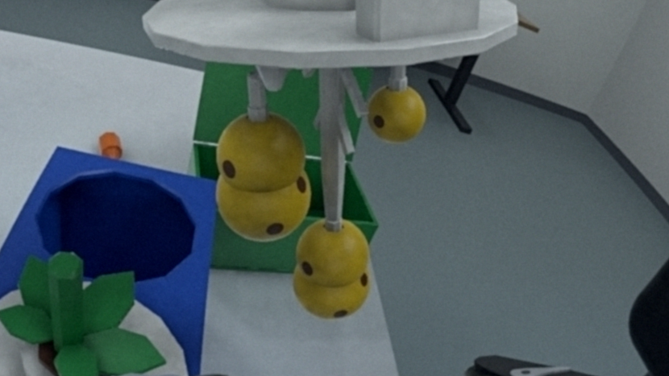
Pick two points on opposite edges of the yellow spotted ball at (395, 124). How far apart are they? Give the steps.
Real span ~ 1.7 cm
Endpoints: (395, 143), (397, 91)
Span in pixels = sqrt((397 - 395)**2 + (143 - 91)**2) = 52 px
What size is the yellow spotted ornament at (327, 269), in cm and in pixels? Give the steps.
Real span ~ 2.7 cm
Endpoints: (295, 269), (368, 269)
Span in pixels = 368 - 295 = 73 px
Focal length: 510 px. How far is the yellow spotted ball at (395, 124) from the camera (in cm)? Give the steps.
Depth = focal length * real span / span in pixels = 510 * 1.7 / 52 = 16.7 cm
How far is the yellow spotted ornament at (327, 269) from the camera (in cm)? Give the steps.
Depth = focal length * real span / span in pixels = 510 * 2.7 / 73 = 18.9 cm
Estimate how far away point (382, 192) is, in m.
2.05
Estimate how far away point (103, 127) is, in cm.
57.1
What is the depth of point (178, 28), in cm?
11.5
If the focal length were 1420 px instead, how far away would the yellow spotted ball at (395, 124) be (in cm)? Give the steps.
Depth = focal length * real span / span in pixels = 1420 * 1.7 / 52 = 46.4 cm
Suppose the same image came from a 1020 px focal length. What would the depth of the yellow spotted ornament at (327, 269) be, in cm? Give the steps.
Depth = focal length * real span / span in pixels = 1020 * 2.7 / 73 = 37.7 cm
